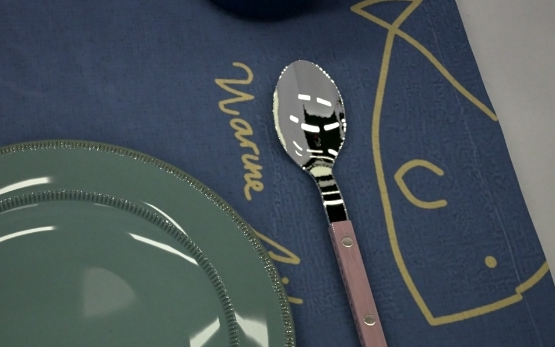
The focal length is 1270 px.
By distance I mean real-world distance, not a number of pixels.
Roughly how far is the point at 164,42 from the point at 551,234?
249 millimetres

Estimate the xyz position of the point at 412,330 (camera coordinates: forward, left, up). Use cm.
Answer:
(67.8, -7.2, -8.4)

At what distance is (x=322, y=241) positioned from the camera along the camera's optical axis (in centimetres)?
69.4

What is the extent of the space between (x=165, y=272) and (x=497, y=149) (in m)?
0.218

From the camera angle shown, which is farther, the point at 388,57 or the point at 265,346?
the point at 388,57

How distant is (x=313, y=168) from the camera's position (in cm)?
71.1

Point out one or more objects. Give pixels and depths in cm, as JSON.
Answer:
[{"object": "spoon", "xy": [303, 111], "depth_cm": 72.4}]

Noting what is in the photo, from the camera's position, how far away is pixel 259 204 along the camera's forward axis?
2.287ft

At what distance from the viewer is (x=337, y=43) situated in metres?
0.764

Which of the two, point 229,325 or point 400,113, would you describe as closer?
point 229,325

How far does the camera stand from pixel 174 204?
2.180 feet

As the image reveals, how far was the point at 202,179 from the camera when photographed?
0.698 metres

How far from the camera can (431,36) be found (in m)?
0.780

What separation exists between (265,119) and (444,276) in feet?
0.441

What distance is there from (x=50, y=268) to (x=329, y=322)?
148 mm

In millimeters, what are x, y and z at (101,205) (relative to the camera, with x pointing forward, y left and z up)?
(663, 92, -17)

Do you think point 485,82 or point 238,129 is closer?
point 238,129

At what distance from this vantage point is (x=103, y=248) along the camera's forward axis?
2.158ft
